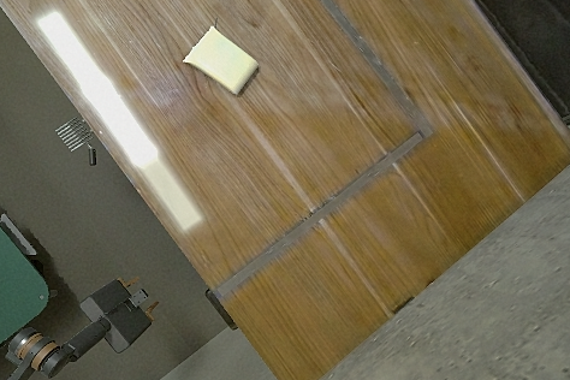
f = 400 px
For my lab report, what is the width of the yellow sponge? The yellow sponge: about 7.1cm.
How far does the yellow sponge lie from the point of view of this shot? 69.3cm or so.
